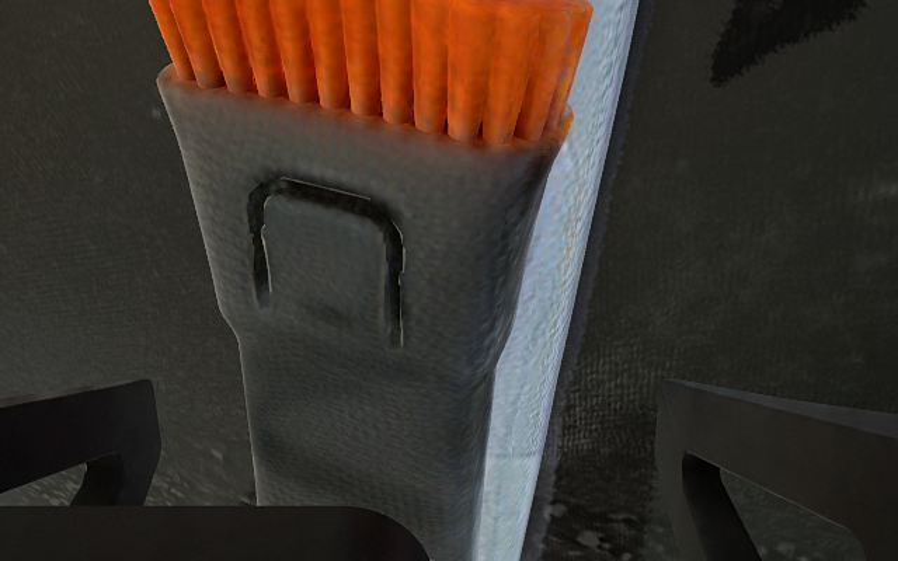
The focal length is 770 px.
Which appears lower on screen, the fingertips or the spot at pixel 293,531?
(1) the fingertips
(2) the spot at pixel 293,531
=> 2
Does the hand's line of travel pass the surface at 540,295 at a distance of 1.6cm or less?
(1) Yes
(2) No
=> 2
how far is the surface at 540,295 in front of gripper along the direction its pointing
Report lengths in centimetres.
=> 1.9cm
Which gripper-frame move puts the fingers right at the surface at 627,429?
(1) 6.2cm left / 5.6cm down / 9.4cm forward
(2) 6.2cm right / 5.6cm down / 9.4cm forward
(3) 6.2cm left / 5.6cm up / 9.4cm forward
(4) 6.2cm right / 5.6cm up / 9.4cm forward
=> 2
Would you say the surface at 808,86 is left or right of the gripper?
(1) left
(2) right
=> 2
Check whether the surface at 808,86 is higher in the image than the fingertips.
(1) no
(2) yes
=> 2
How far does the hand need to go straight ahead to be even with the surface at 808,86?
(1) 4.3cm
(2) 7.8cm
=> 1
